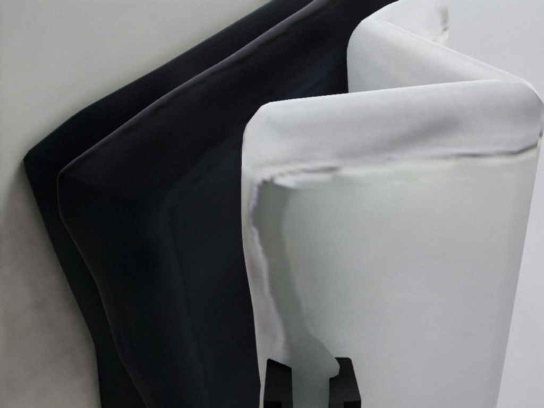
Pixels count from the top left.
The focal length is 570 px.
How far off is the spot at (199, 76) from whoever took this picture? (Unit: cm) A rough figure will do. Answer in JSON.

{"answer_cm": 20}

If I'm looking through this camera, how far away is the spot at (418, 220)? (Unit: cm) A rough figure will do. Answer in JSON.

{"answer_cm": 17}

Give me the range from the camera to the spot at (230, 285). (Unit: cm) A rough figure will do. Answer in JSON.

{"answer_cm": 22}

So how far away from us is the spot at (329, 161) in this picture? (Unit: cm) A rough figure will do. Answer in JSON.

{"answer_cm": 15}

What is the distance between the camera and the spot at (186, 245)? (Unit: cm) A rough figure will do. Answer in JSON.

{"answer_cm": 19}

Depth of the spot at (193, 278) from the viewer? (Unit: cm) A rough figure will do. Answer in JSON.

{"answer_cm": 19}

